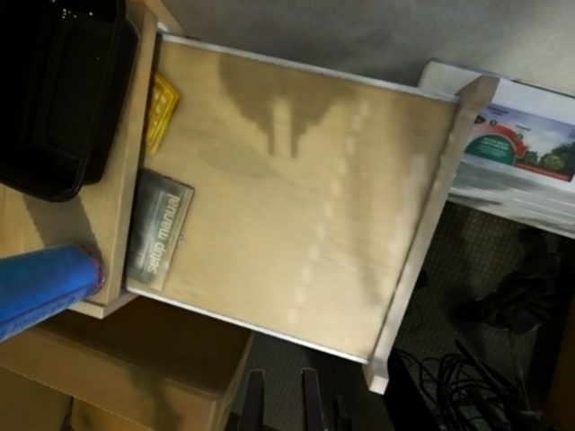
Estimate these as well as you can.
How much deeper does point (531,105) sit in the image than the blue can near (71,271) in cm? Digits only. 7.4
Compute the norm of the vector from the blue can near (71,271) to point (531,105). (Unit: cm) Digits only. 64.1
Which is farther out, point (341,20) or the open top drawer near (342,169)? point (341,20)
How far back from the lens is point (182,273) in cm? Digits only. 29.2
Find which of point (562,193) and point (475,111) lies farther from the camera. point (562,193)
